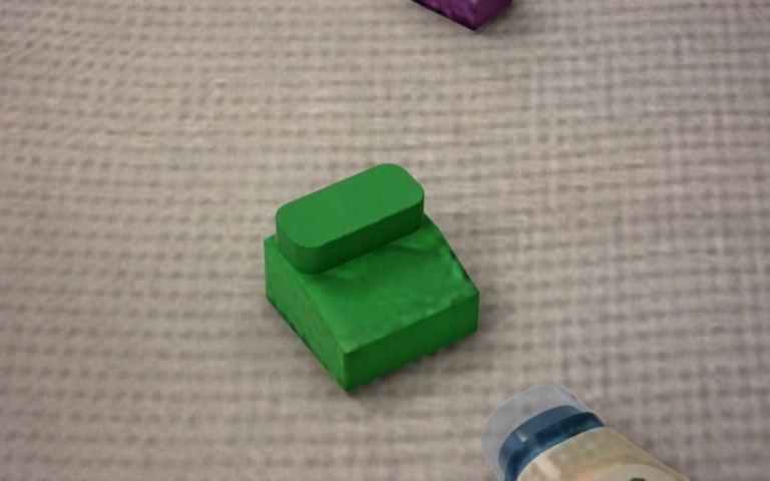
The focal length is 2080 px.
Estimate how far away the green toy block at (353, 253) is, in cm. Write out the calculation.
True size ~ 8.0 cm
Edge pixels: (322, 188), (405, 364)
Size in pixels = sqrt((405 - 322)**2 + (364 - 188)**2) = 195 px
Distance from the camera = focal length * true size / size in pixels = 2080 * 8.0 / 195 = 85.3 cm
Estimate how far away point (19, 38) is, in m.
1.004
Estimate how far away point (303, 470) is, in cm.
81.0
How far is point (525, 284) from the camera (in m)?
0.886
